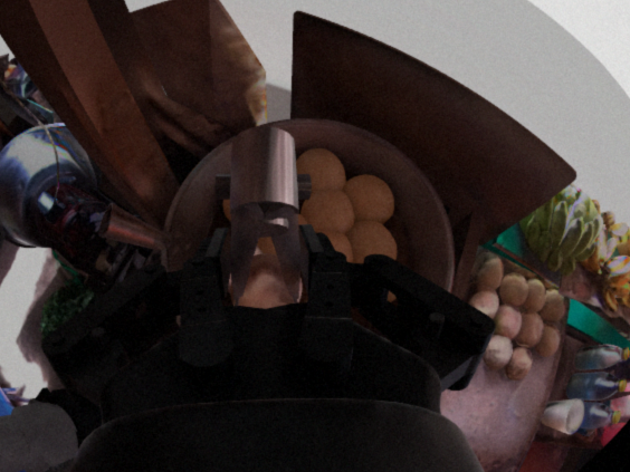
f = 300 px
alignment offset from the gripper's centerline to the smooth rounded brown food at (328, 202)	0.089 m to the right, 0.046 m down
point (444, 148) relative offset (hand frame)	0.276 m to the right, 0.034 m up, 0.260 m forward
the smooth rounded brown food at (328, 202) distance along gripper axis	0.240 m
